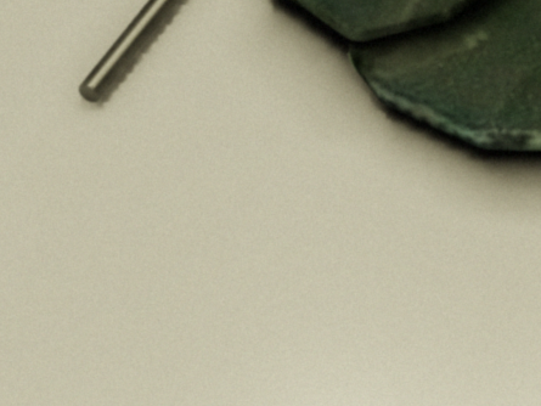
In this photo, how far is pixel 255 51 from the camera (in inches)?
50.26

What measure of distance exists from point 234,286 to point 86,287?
0.035 m

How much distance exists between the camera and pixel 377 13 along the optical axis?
1251 millimetres

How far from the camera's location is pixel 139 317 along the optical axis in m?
1.224

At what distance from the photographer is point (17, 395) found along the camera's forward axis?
1.209 metres

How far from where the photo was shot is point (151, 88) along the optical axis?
1.268m

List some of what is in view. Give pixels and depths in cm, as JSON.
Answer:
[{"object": "long metal pin", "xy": [122, 51], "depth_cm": 126.8}]

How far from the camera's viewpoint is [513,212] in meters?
1.247

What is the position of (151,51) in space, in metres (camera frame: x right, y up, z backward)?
(-0.030, 0.038, -1.276)

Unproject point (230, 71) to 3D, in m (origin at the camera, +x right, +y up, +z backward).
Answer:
(-0.010, 0.033, -1.272)

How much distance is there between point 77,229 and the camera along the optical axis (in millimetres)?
1240

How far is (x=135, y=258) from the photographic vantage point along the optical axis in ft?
4.053
